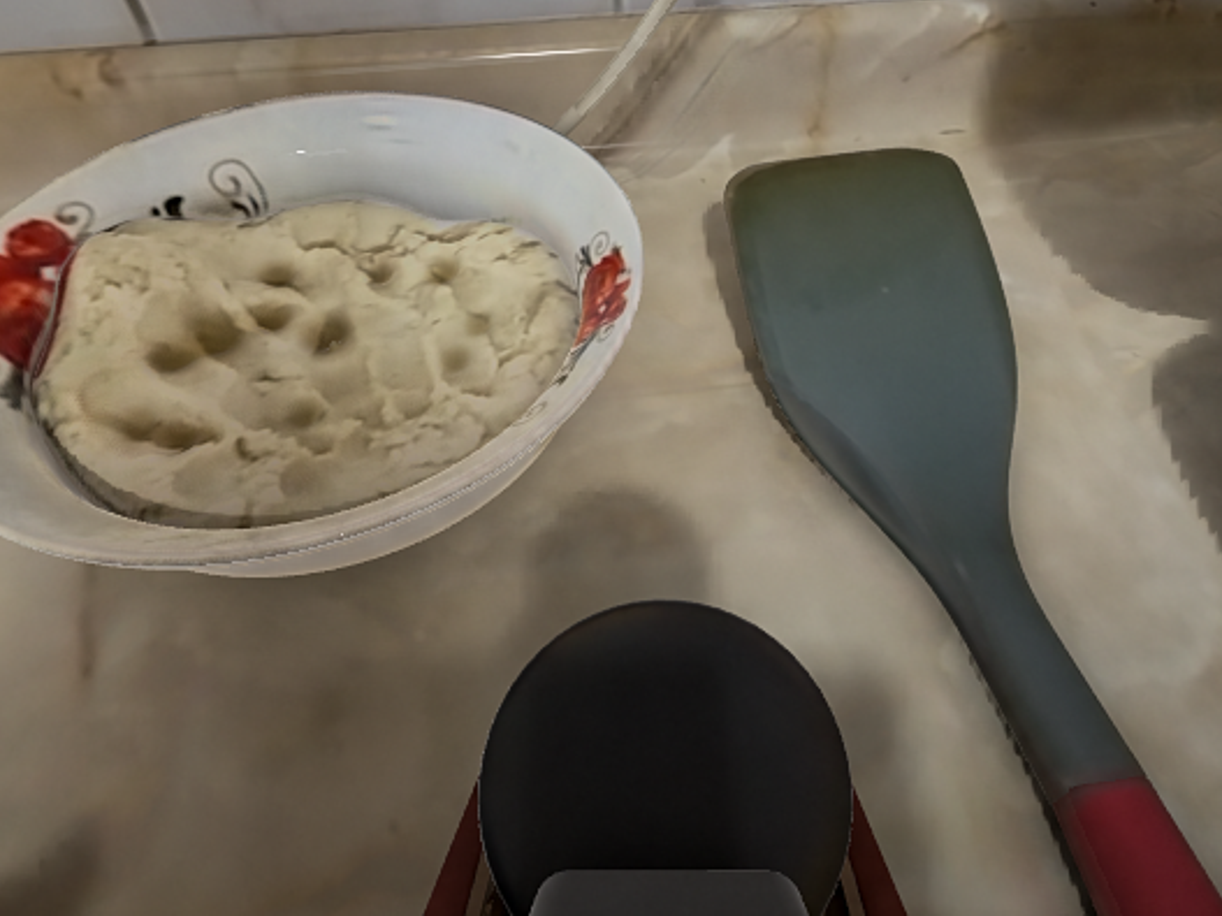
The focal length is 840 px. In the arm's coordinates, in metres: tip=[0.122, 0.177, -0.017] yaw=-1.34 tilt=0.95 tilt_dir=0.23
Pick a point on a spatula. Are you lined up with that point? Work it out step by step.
Spatula: at (859, 230)
Going straight down, the gripper lands at: (662, 863)
Error right in the picture ~ 0.070 m
Error up in the picture ~ 0.193 m
Picture right, in the arm's axes = (cos(yaw), sin(yaw)) = (cos(-1.34), sin(-1.34)) = (0.229, -0.973)
Picture up, in the arm's axes = (-sin(yaw), cos(yaw)) = (0.973, 0.229)
Move = error right * picture right + error up * picture up = 0.070 * (0.229, -0.973) + 0.193 * (0.973, 0.229) = (0.204, -0.024) m
Target = tip + move = (0.122, 0.177) + (0.204, -0.024) = (0.326, 0.153) m
Distance to move = sqrt(0.204**2 + (-0.024)**2) = 0.205 m
Lined up (within 0.02 m)? 0.205 >= 0.02, so no
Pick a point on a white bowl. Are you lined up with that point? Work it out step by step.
White bowl: at (295, 156)
Going straight down, the gripper lands at: (662, 863)
Error right in the picture ~ -0.137 m
Error up in the picture ~ 0.229 m
Picture right, in the arm's axes = (cos(yaw), sin(yaw)) = (cos(-1.34), sin(-1.34)) = (0.229, -0.973)
Picture up, in the arm's axes = (-sin(yaw), cos(yaw)) = (0.973, 0.229)
Move = error right * picture right + error up * picture up = -0.137 * (0.229, -0.973) + 0.229 * (0.973, 0.229) = (0.191, 0.186) m
Target = tip + move = (0.122, 0.177) + (0.191, 0.186) = (0.313, 0.363) m
Distance to move = sqrt(0.191**2 + 0.186**2) = 0.267 m
Lined up (within 0.02 m)? 0.267 >= 0.02, so no
